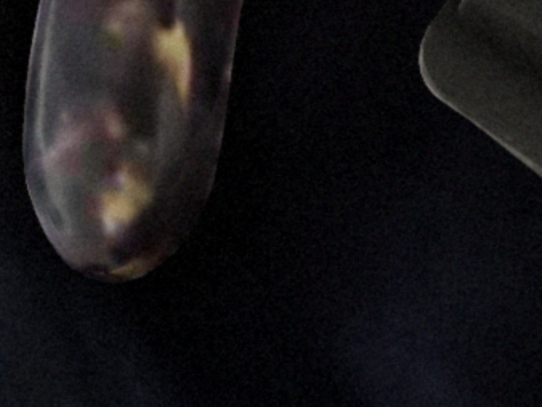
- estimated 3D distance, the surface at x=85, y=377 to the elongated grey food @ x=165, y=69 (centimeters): 4.9
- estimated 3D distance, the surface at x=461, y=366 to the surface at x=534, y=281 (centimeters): 2.1
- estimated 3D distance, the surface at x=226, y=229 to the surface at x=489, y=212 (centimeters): 4.5
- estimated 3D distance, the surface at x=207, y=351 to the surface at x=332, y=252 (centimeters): 2.8
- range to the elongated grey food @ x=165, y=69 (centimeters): 33.7
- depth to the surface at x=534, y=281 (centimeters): 36.1
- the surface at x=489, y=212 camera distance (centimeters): 36.5
